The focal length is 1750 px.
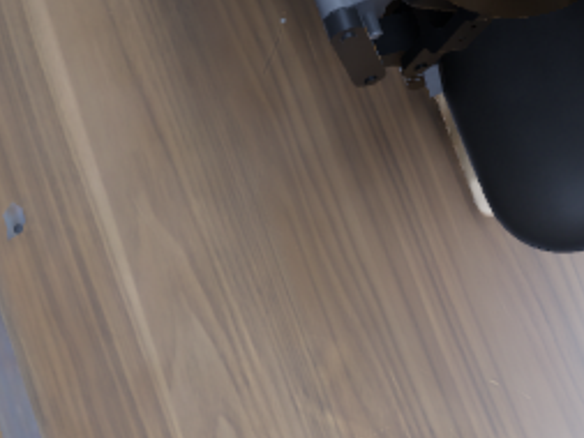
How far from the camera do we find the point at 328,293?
3.086 feet

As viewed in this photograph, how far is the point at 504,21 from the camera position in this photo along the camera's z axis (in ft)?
2.106

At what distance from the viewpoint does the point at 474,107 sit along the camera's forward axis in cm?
64.0

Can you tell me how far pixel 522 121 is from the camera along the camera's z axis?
0.633 m

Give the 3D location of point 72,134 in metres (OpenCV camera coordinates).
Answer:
(-0.121, -0.047, 0.983)

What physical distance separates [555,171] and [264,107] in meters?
0.363

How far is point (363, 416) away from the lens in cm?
92.3

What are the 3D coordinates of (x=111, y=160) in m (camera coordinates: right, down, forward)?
(-0.099, -0.033, 0.976)

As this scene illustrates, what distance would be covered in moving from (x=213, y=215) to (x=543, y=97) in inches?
14.02

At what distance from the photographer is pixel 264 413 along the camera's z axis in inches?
36.66

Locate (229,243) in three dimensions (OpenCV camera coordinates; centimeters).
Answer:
(-3.4, 1.3, 95.5)

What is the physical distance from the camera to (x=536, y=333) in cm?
91.9

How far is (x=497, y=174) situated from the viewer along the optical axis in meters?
0.634

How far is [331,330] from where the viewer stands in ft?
3.071

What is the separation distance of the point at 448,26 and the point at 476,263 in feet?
1.209
